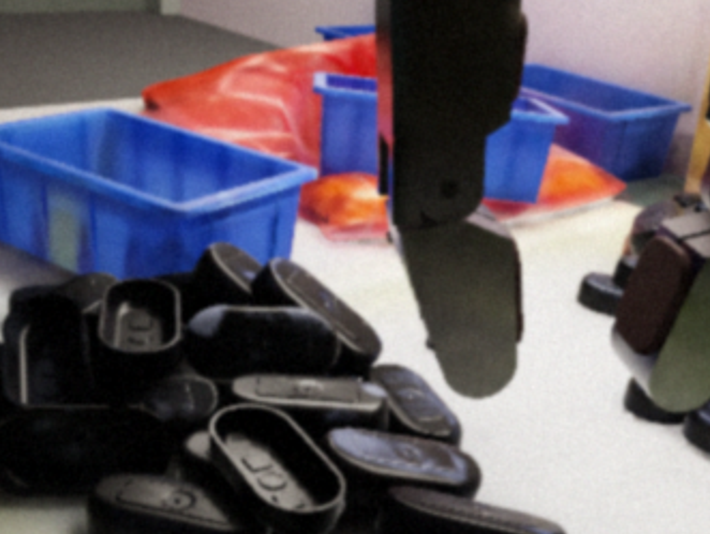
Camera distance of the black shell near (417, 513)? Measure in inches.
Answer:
about 11.1 inches
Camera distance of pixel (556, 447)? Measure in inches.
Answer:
about 14.3 inches
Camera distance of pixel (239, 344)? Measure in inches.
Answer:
about 13.8 inches
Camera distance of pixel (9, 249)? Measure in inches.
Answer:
about 19.3 inches
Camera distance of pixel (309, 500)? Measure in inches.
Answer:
about 11.6 inches
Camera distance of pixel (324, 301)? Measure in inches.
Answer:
about 14.9 inches
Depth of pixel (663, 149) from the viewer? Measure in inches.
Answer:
about 28.5 inches
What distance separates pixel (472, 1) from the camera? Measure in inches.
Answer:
about 9.2 inches
